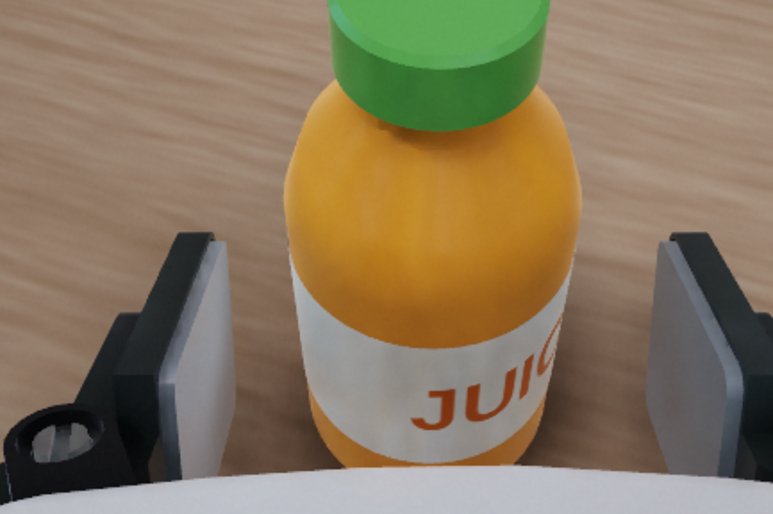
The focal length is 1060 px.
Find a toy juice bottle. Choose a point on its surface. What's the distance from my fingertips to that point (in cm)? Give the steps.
Where the fingertips would meet: pixel (441, 306), depth: about 17.1 cm
Toy juice bottle: pixel (415, 350), depth: about 14.2 cm
Forward = object depth - fingertip depth = 14.2 - 17.1 = -2.9 cm
Right of the fingertips: about -0.4 cm
Down from the fingertips: about 0.1 cm
Straight-line distance = sqrt(forward^2 + right^2 + down^2) = sqrt((-2.9)^2 + (-0.4)^2 + 0.1^2) = 2.9 cm
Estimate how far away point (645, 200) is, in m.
0.224
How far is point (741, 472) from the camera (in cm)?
12.8
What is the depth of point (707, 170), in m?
0.229
